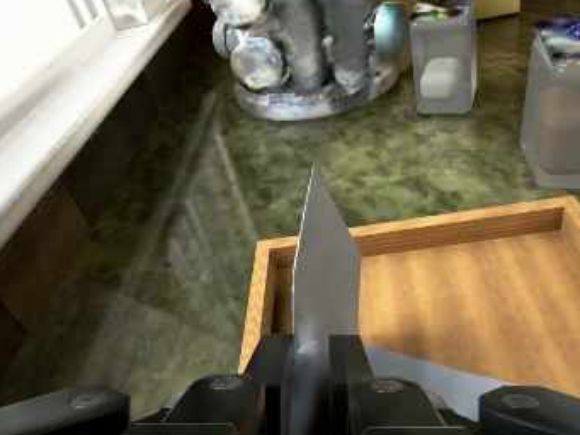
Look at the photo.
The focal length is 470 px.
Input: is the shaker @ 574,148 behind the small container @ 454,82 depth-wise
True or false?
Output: false
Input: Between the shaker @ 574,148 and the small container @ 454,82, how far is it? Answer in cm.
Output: 13 cm
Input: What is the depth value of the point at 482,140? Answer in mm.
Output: 352 mm
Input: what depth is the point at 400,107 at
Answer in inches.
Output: 16 in
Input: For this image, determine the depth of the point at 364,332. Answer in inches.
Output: 9 in
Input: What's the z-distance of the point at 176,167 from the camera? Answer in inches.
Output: 17 in
